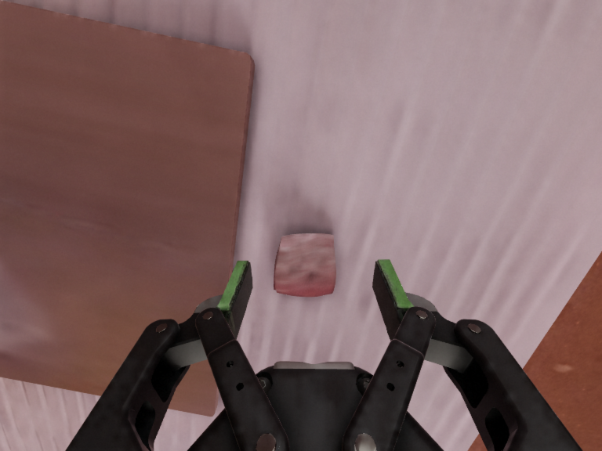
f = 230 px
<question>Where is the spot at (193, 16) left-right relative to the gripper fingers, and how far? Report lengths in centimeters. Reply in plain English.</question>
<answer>Probably 7.9 centimeters left.</answer>
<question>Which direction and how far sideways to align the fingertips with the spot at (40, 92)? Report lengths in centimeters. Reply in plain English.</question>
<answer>Just about 18.7 centimeters left.</answer>
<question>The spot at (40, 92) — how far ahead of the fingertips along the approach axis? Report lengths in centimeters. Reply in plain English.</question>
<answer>I'd say 5.1 centimeters.</answer>
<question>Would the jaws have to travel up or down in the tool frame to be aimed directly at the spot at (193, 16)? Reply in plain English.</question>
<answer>Go up.</answer>
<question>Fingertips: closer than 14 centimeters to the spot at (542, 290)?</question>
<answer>Nope</answer>
